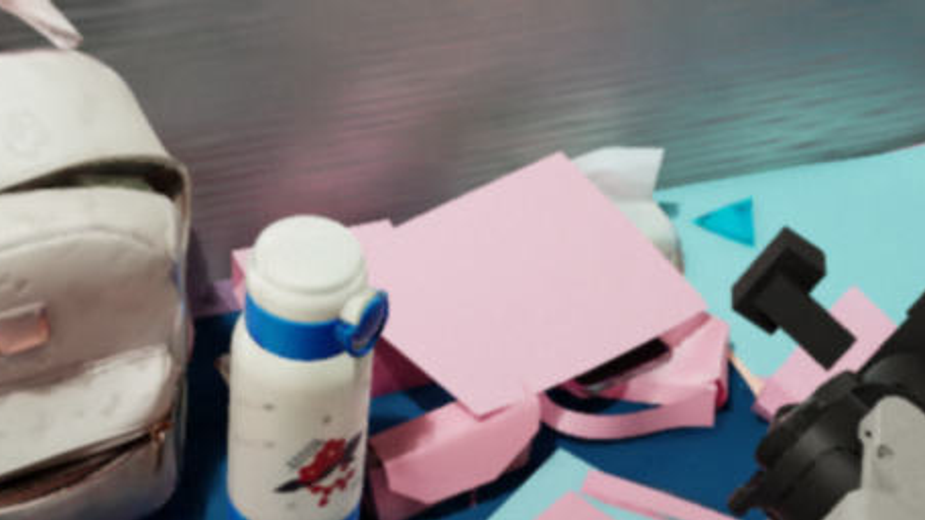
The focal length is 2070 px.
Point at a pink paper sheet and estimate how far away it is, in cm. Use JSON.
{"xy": [592, 297], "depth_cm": 128.8}
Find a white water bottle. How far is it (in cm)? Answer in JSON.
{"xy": [289, 451], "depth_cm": 108.1}
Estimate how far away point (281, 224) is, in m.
1.040
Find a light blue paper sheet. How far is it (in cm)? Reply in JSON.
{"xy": [541, 484], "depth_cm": 124.3}
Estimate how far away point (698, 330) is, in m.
1.329
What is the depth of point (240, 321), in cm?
106.4
